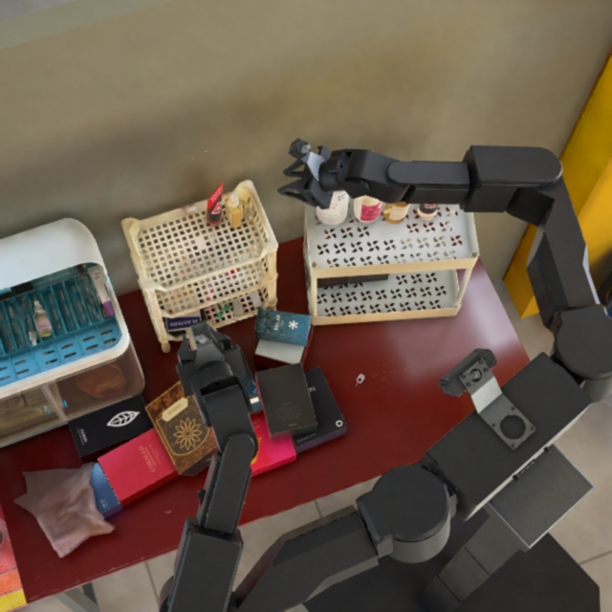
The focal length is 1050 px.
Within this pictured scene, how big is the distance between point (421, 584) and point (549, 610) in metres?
0.327

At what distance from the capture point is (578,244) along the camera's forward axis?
1.807 meters

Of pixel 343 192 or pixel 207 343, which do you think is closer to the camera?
pixel 207 343

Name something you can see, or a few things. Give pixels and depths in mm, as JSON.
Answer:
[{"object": "black box", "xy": [96, 443], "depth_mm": 2231}, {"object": "pinkish red box", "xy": [147, 458], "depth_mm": 2210}, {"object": "dark grey box", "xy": [275, 398], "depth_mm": 2222}]

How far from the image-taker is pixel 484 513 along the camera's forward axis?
273.2 centimetres

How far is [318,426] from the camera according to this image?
2246 millimetres

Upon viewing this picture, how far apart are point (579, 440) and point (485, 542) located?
128.7 centimetres

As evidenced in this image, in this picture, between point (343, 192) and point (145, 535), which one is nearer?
point (343, 192)

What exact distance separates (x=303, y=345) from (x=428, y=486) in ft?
2.509

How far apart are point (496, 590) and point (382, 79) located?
1.367m

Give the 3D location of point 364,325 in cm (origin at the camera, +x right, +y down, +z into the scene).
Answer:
(13.5, 4.5, 240.0)

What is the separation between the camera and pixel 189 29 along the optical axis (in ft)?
5.487

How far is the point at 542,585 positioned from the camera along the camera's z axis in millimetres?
2662

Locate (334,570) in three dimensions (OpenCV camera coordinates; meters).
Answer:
(0.042, 0.397, 1.569)

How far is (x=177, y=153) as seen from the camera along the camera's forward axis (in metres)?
1.979

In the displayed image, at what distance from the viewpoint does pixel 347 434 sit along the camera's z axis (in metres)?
2.295

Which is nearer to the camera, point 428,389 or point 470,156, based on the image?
point 470,156

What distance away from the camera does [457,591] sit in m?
2.265
